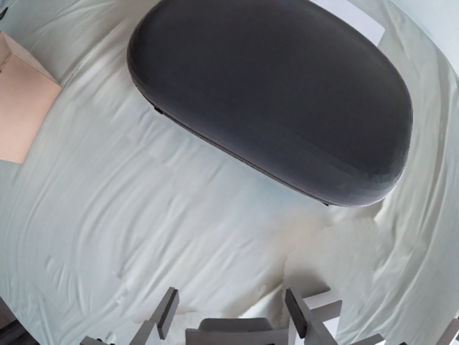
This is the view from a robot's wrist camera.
- Horizontal and vertical move so the jaws point at the surface at <308, 294>? I need it in centimetres. Reply in plain English.
- The lateral and vertical move bringing the gripper in line with the surface at <308, 294> is 9.8 centimetres to the right and 6.2 centimetres down.
- Horizontal and vertical move so the jaws point at the surface at <85, 289>? I need it in centimetres. Reply in plain English.
- The lateral and vertical move bringing the gripper in line with the surface at <85, 289> is 20.1 centimetres to the left and 6.8 centimetres down.
- Tell me how much farther the gripper must advance to line up with the surface at <308, 294>. I need it in centimetres. Reply in plain English.
- In the pointing direction, the distance still to close between the jaws and the surface at <308, 294> is 7.7 centimetres.
- What's the remaining forward stroke to the surface at <85, 289>? I need it in centimetres. Reply in plain English.
- For the fingertips to be even with the surface at <85, 289>, the arm must advance 6.1 centimetres.
- What's the straight-line gap from fingertip to the surface at <265, 288>? I need it in centimetres. Reply in plain English.
- Distance from the claw tips to the surface at <265, 288> is estimated at 9.5 centimetres.
